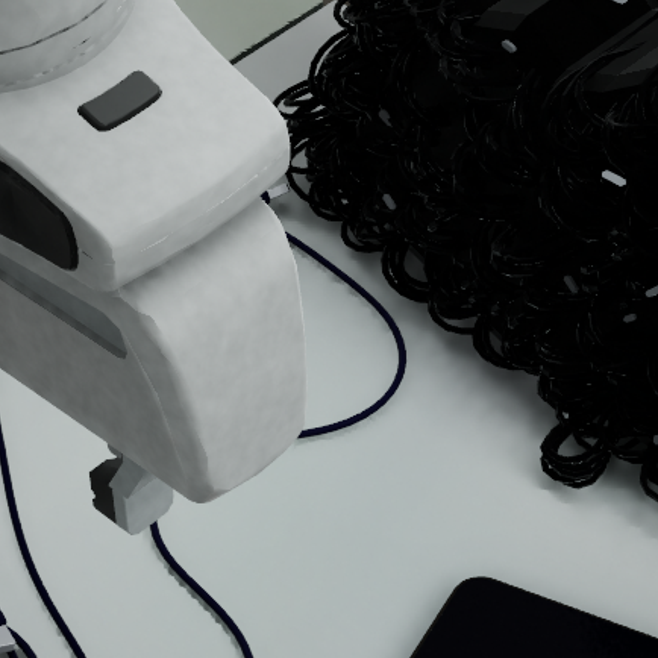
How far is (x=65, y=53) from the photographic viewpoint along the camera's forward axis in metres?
0.66

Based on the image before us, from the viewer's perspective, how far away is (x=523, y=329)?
121.1 centimetres

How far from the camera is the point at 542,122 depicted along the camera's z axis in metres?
1.12

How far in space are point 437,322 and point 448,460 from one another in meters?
0.08

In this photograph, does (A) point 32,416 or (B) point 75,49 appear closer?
(B) point 75,49

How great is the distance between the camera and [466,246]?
4.032 feet

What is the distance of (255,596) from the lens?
1.14 metres

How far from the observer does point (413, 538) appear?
115.8 cm

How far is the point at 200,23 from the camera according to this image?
1.43 m

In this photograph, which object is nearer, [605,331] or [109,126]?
[109,126]

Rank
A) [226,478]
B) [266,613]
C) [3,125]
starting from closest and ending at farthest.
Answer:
[3,125], [226,478], [266,613]

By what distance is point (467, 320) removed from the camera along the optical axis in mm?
1255

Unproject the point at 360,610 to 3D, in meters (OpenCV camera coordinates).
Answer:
(0.013, 0.117, 1.130)

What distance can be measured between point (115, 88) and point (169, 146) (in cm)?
2.0

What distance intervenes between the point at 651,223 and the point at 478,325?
0.16 m

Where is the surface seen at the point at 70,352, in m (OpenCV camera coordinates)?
(-0.067, 0.006, 0.705)

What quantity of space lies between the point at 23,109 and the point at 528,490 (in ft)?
1.84

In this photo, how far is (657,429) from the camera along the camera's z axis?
45.54 inches

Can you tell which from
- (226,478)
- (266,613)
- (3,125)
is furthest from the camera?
(266,613)

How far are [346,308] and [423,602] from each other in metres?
0.18

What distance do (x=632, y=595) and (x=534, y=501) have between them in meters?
0.07

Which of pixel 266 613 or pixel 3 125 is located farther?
pixel 266 613

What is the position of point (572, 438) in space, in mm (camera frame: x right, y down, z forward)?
(107, 48, 1197)
